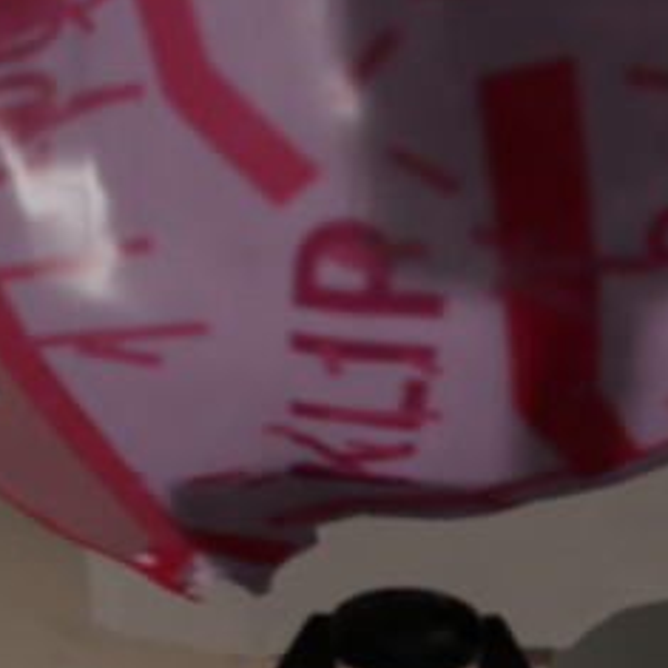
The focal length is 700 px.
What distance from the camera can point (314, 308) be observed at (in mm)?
77

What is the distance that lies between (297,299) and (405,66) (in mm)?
28

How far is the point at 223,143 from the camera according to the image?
0.071 m

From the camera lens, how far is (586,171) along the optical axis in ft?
0.208

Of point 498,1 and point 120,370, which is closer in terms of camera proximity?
point 498,1

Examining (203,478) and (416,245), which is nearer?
(416,245)

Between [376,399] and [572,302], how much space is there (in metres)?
0.027

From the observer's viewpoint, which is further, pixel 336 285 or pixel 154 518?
pixel 154 518

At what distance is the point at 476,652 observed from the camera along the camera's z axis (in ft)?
0.357

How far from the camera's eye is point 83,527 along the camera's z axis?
11.2 cm

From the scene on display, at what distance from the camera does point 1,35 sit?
0.071 m

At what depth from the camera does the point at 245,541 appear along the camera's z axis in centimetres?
10.9

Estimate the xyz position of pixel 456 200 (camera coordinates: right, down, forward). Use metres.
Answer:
(0.012, -0.013, 0.068)

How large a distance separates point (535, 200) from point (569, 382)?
22mm

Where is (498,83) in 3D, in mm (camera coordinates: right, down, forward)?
(15, -24, 62)

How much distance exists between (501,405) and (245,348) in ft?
0.103

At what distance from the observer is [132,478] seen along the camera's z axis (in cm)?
10.0
